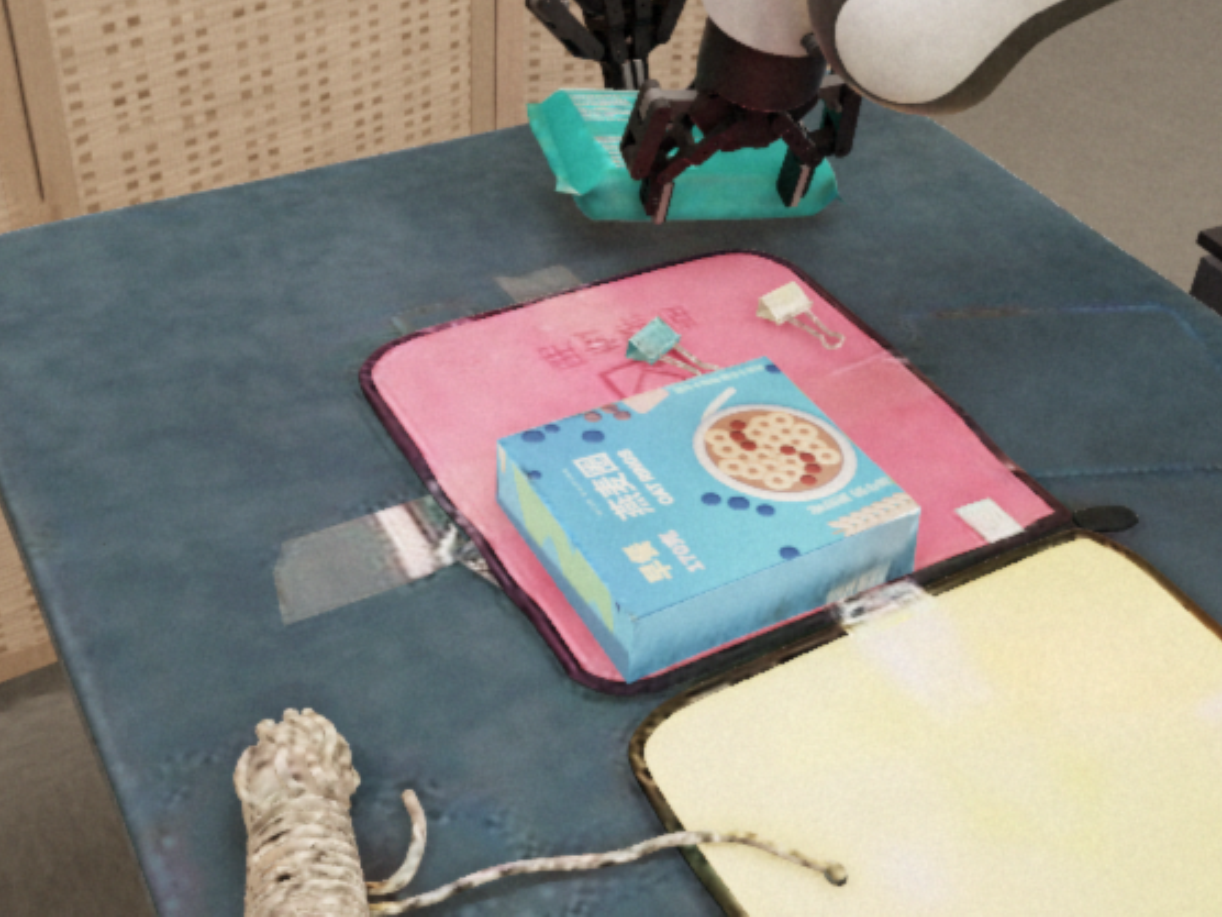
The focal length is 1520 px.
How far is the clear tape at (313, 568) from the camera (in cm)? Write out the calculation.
Real size ≈ 9.3 cm
Edges: (275, 587), (452, 525)
Size in pixels = √((452 − 275)² + (587 − 525)²) = 188 px
Distance = focal length × real size / size in pixels = 1520 × 9.3 / 188 = 75.2 cm
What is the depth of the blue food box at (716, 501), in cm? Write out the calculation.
Real size ≈ 17.0 cm
Edges: (545, 568), (857, 446)
Size in pixels = √((857 − 545)² + (568 − 446)²) = 335 px
Distance = focal length × real size / size in pixels = 1520 × 17.0 / 335 = 77.1 cm
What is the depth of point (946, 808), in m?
0.647
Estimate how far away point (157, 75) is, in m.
1.329
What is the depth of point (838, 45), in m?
0.706
